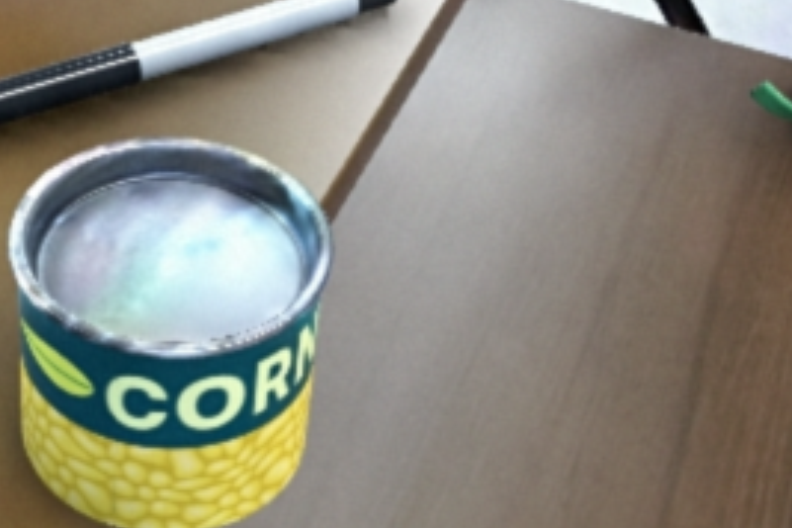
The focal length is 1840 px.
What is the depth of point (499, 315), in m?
0.626
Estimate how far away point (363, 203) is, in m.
0.670
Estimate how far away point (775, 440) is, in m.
0.585
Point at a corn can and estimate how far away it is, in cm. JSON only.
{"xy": [206, 419], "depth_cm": 36.5}
